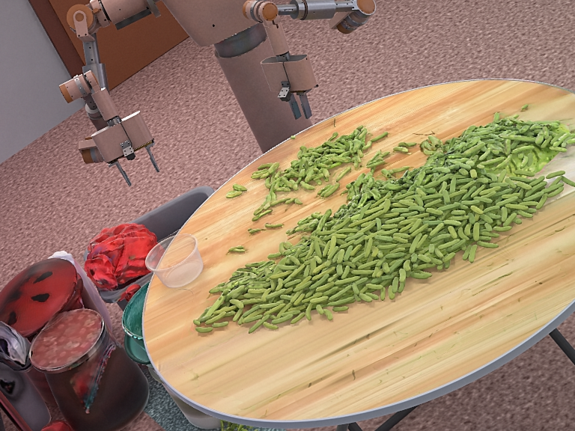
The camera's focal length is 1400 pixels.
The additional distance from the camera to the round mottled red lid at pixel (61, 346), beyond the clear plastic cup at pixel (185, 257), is 2.6 ft.
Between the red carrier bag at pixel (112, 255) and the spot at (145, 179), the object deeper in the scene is the spot at (145, 179).
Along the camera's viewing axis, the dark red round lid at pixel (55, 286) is 14.1 ft out.
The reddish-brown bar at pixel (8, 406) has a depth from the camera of 12.9 ft.
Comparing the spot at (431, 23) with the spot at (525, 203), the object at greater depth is the spot at (431, 23).
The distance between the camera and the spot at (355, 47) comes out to 18.4 ft.
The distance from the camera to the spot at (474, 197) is 9.9 ft.
